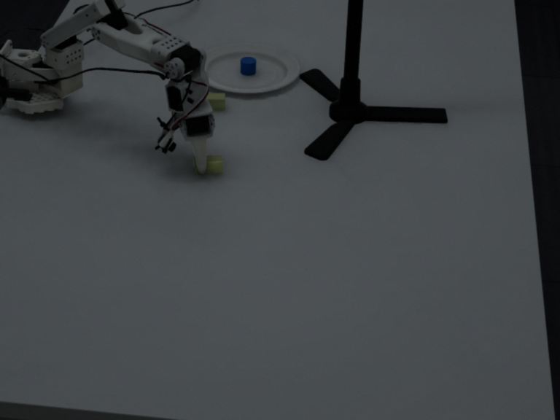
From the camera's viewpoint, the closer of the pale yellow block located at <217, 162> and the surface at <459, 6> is the pale yellow block located at <217, 162>.
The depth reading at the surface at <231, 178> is one hundred seventy-three centimetres.
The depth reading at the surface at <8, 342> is one hundred forty-two centimetres.
